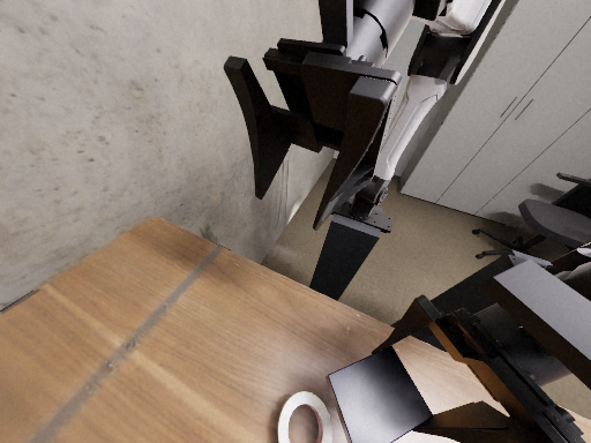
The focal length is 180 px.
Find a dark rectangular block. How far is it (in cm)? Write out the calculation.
Location: (371, 406)
Edge pixels: (339, 417), (414, 383)
Size in the image = sqrt((414 - 339)**2 + (417 - 383)**2) = 82 px
Real size ~ 9.3 cm
Depth = focal length * real size / size in the image = 180 * 9.3 / 82 = 20.4 cm
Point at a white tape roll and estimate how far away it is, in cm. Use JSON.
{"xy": [284, 418], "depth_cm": 22.3}
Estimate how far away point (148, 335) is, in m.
0.292
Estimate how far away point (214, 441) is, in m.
0.223
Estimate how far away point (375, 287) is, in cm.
132.8
